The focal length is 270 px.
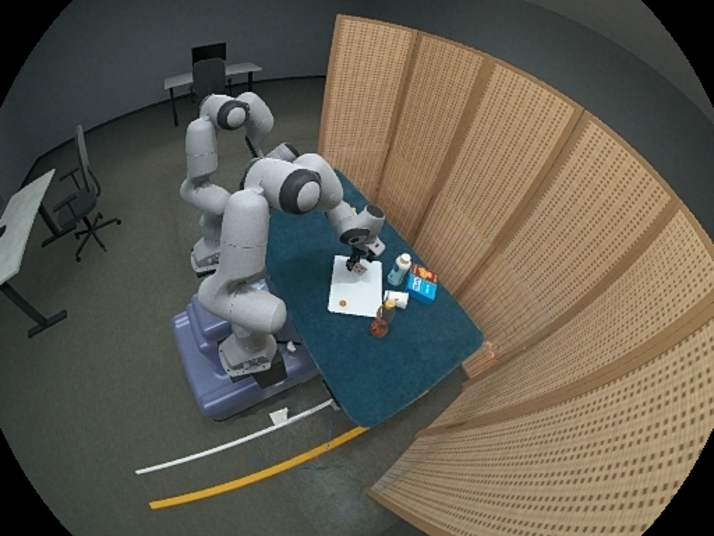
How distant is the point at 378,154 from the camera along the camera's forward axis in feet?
5.654

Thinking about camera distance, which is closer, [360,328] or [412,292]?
[360,328]

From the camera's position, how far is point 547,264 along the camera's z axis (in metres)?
0.988

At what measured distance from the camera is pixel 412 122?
1434 mm

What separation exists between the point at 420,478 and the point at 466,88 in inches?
69.82

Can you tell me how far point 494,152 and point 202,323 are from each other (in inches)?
57.11

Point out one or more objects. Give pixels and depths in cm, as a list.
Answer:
- clear bottle (382, 311): 92.9 cm

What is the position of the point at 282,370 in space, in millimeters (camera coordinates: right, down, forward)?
(-317, 435, 1058)

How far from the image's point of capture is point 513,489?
0.408 metres

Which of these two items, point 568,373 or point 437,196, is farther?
point 437,196

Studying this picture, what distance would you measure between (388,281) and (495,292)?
611 mm

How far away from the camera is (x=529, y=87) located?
0.768m

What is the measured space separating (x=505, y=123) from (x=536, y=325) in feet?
3.138

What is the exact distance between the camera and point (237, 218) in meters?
0.505

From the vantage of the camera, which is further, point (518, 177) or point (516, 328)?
point (516, 328)

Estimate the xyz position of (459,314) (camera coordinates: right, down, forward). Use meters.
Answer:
(0.479, 0.218, 1.185)

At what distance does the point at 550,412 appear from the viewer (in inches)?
21.38

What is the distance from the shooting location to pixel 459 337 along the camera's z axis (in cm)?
111.3
